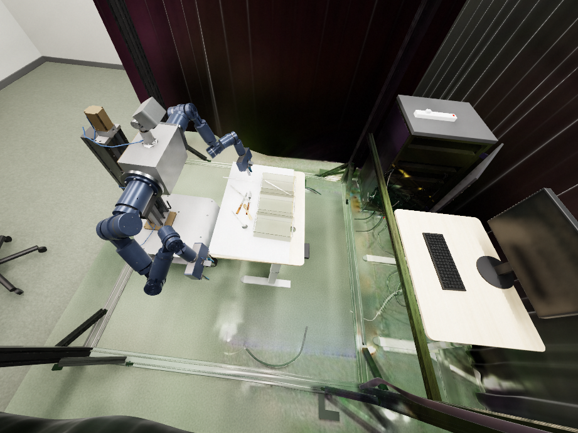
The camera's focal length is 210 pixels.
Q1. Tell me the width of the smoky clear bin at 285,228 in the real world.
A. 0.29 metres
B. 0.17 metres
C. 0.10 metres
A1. B

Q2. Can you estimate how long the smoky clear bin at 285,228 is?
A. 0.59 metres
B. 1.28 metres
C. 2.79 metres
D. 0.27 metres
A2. D

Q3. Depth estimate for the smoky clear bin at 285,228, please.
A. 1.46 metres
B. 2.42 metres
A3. A

